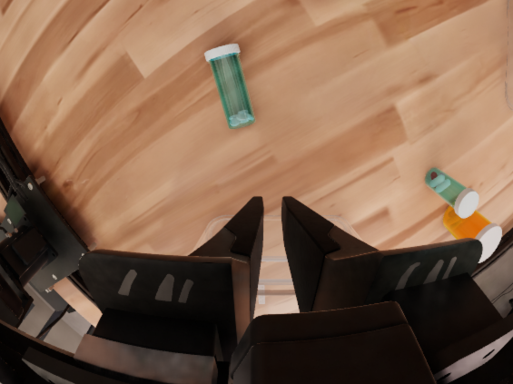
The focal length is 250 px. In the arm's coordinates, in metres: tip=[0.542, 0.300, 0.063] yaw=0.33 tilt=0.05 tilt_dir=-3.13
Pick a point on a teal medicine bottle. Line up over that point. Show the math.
Teal medicine bottle: pixel (237, 114)
Going straight down, the gripper lands at: (267, 144)
Error right in the image ≈ -0.022 m
Error up in the image ≈ 0.028 m
Image right, in the arm's axes = (cos(yaw), sin(yaw)) = (cos(0.33), sin(0.33)) = (0.946, 0.324)
Image up, in the arm's axes = (-sin(yaw), cos(yaw)) = (-0.324, 0.946)
Move = error right × image right + error up × image up = -0.022 × (0.946, 0.324) + 0.028 × (-0.324, 0.946) = (-0.030, 0.019) m
Target = tip + move = (0.542, 0.300) + (-0.030, 0.019) = (0.512, 0.319) m
Distance to move = √((-0.030)² + 0.019²) = 0.036 m
Already lined up (within 0.02 m)? 0.036 ≥ 0.02, so no
